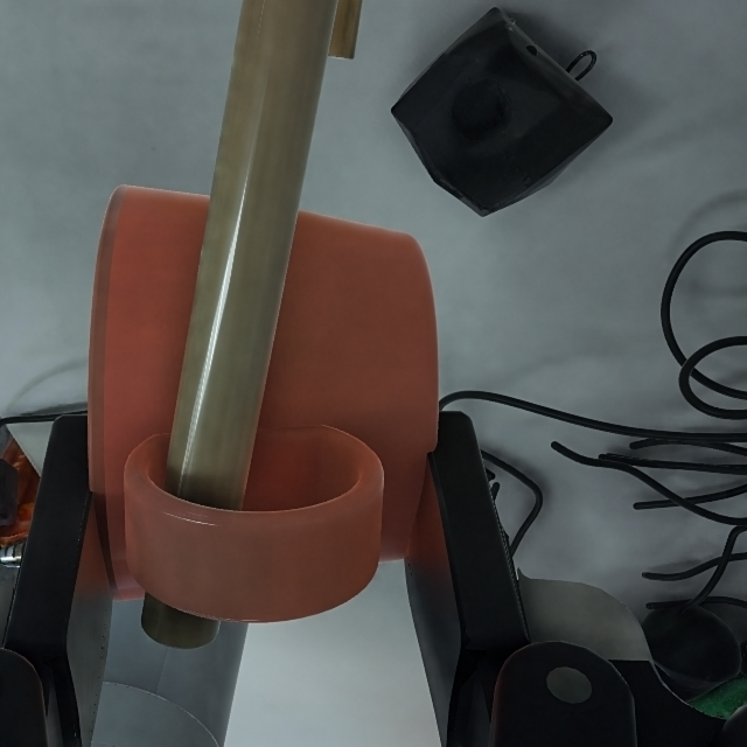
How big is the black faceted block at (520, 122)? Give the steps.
Actual size ~ 6.4 cm
Endpoints: (447, 47), (565, 169)
Size in the image = sqrt((565 - 447)**2 + (169 - 47)**2) = 170 px
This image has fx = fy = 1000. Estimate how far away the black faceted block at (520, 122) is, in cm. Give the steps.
Depth = focal length * actual size / size in the image = 1000 * 6.4 / 170 = 37.6 cm
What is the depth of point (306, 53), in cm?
9.1
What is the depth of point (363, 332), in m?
0.12
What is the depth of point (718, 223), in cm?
43.0
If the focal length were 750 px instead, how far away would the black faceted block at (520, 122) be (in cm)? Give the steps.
Depth = focal length * actual size / size in the image = 750 * 6.4 / 170 = 28.2 cm
